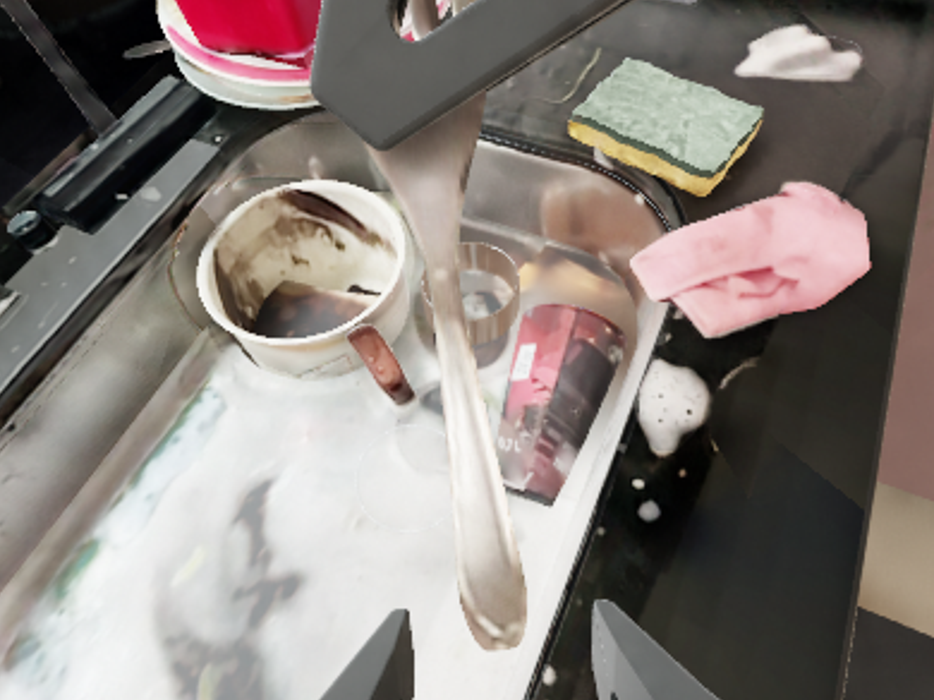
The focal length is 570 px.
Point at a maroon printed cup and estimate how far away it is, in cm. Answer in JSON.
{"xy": [552, 360], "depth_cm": 41.5}
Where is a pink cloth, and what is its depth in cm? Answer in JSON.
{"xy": [827, 238], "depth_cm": 35.1}
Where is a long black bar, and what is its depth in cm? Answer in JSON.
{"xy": [171, 113], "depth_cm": 42.3}
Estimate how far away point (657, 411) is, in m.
0.305
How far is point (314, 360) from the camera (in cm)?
42.1
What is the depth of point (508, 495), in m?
0.396
